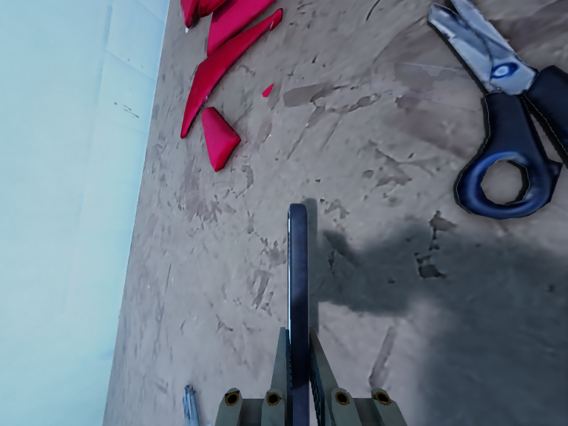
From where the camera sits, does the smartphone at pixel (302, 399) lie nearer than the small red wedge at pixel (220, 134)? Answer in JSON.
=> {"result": true}
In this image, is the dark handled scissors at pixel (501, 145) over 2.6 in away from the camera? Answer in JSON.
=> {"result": true}
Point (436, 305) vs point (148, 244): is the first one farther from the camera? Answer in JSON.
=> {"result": false}
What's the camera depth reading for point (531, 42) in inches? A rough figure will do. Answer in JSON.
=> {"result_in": 5}
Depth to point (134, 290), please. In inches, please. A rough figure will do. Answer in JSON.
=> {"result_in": 25}
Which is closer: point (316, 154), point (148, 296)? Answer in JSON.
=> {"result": "point (316, 154)"}
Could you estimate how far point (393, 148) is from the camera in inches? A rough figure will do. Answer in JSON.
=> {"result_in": 7}
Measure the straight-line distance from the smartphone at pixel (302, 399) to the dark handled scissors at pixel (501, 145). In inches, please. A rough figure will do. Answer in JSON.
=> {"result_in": 9}
